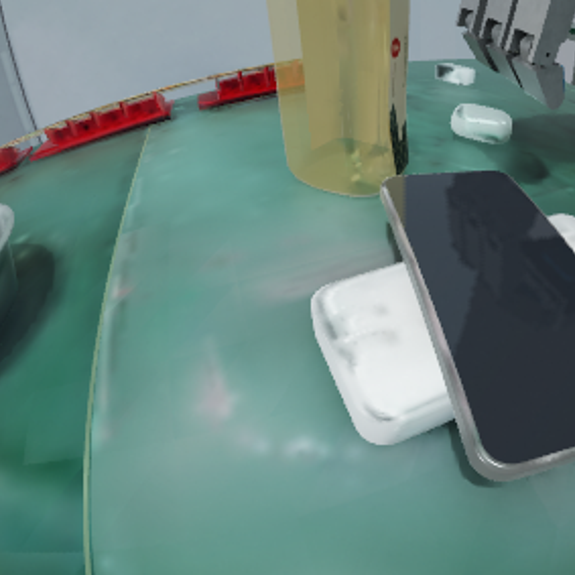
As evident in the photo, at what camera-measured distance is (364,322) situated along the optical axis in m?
0.139

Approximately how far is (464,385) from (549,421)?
2.8 centimetres

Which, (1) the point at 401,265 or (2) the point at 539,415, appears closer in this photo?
(2) the point at 539,415

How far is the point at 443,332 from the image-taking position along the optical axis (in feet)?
0.385

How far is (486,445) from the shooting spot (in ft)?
0.289

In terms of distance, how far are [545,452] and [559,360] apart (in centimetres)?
3.3

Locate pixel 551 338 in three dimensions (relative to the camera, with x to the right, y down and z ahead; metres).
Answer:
(0.085, 0.018, 0.107)

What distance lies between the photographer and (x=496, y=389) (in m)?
0.099

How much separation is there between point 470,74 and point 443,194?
0.358m

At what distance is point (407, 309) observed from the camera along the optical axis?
0.140 metres

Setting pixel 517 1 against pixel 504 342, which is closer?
pixel 504 342

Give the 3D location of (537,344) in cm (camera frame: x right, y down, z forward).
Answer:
(7.8, 1.9, 10.6)

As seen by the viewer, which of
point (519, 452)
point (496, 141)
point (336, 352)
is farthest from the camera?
point (496, 141)

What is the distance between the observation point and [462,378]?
4.10 inches

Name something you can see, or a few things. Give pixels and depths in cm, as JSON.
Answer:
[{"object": "red slotted strip", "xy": [70, 133], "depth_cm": 42.0}, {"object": "smartphone", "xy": [529, 340], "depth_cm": 10.8}, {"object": "white power bank", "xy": [385, 356], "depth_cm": 12.7}, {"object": "white earbud case", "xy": [488, 129], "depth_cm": 26.7}]

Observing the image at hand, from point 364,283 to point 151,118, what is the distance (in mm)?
393

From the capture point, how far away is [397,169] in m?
0.240

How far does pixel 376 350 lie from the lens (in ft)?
0.423
